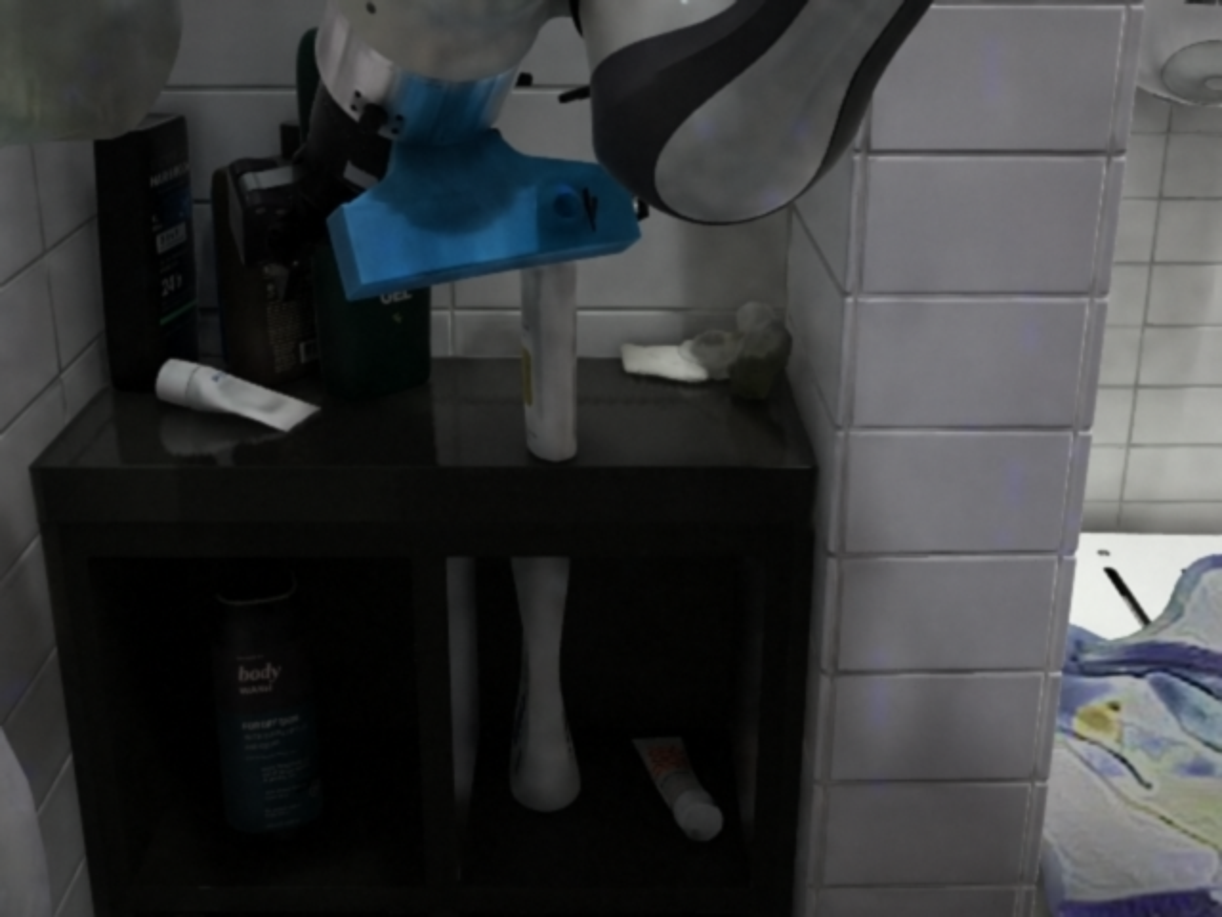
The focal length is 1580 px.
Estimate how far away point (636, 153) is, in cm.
58.8
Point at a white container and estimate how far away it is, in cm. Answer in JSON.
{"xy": [547, 360], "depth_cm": 87.4}
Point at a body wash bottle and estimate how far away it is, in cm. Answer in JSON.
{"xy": [283, 791], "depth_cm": 102.6}
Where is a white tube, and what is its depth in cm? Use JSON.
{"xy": [285, 411], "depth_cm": 96.1}
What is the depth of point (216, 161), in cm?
103.7
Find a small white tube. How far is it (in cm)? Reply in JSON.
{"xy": [673, 770], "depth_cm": 108.3}
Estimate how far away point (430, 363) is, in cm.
103.1
